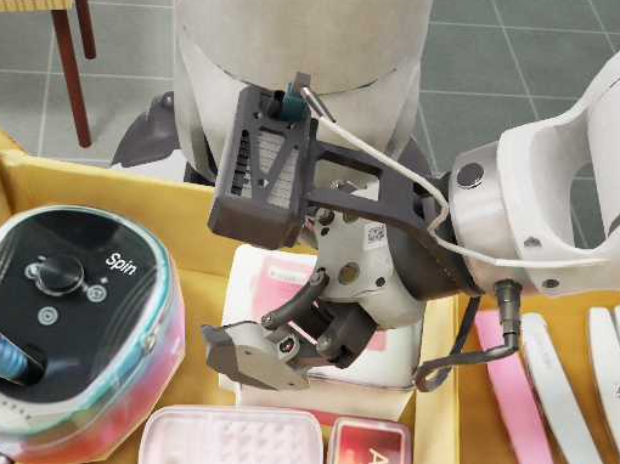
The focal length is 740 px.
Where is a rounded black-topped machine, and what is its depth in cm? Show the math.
Pixel: (48, 284)
Opposite edges: (48, 203), (92, 461)
Size in pixels = √((92 − 48)² + (461 − 203)²) = 262 px
Actual size ≈ 17.9 cm
Depth = focal length × actual size ÷ size in pixels = 740 × 17.9 ÷ 262 = 50.6 cm
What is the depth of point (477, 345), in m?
0.596
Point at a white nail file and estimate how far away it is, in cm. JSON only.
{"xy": [610, 380], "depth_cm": 58.5}
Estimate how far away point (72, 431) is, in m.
0.447
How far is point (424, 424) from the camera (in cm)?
51.2
